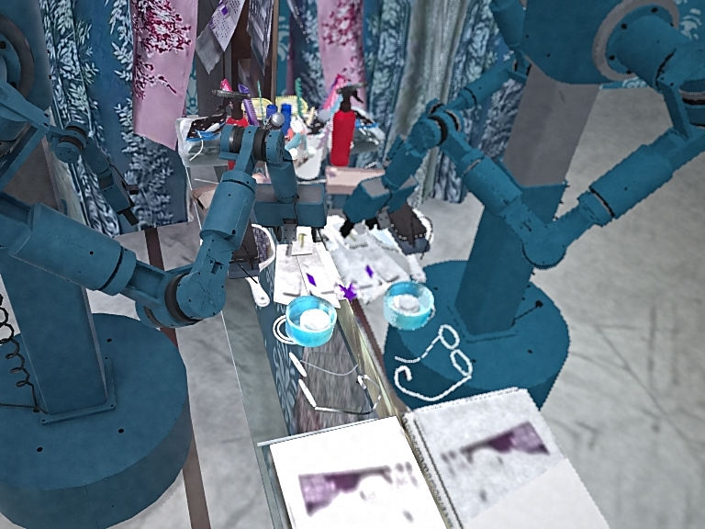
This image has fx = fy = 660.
Ranking the spot at pixel (637, 190) and the blue jar at (310, 328) by depth, the farther comes out as the blue jar at (310, 328).
The white flat strip at (336, 286) sits 133.7 cm from the camera.
The depth of the black blue packet at (208, 129) is 164.2 cm.
From where the picture was taken, the spot at pixel (685, 392) is about 51.4 cm away.
Of the spot at pixel (464, 389) and the spot at pixel (20, 266), the one in front from the camera's view is the spot at pixel (464, 389).
Measured from the camera, the spot at pixel (479, 86) is 74.5 cm away.
Of the spot at pixel (564, 290) and the spot at pixel (445, 308), the lower depth value goes to the spot at pixel (564, 290).
